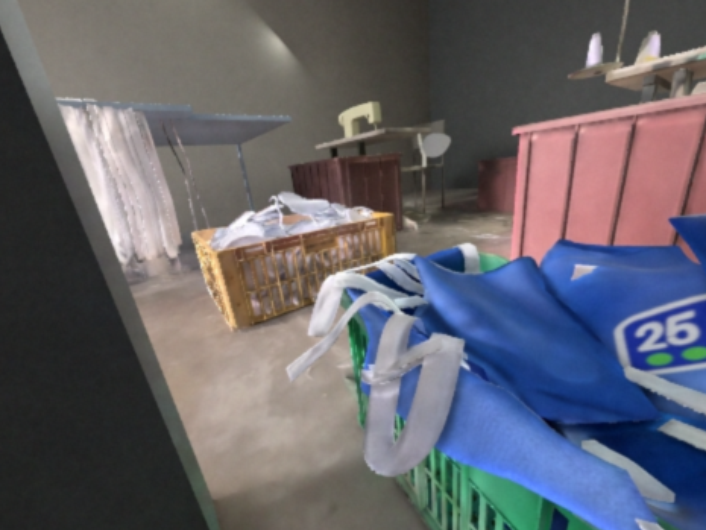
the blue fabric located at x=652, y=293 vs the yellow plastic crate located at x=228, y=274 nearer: the blue fabric
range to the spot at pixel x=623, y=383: 29.7 cm
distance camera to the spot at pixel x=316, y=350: 42.8 cm
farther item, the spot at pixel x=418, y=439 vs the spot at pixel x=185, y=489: the spot at pixel x=185, y=489
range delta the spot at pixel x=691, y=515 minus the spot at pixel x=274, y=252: -78.3 cm
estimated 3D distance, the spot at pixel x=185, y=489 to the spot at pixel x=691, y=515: 40.9 cm
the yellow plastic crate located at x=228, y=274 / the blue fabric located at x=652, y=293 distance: 94.2 cm
